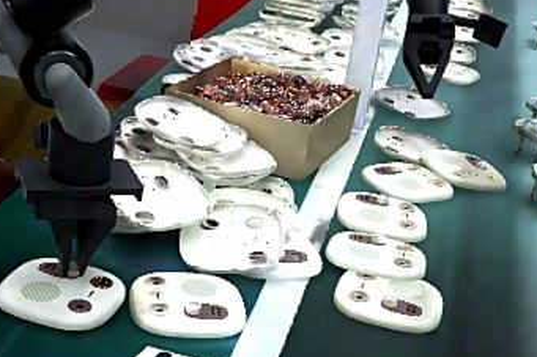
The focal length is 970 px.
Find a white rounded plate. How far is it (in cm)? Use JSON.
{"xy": [227, 249], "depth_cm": 98.1}
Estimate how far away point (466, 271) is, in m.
1.047
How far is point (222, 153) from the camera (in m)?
1.106
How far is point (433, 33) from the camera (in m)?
1.391
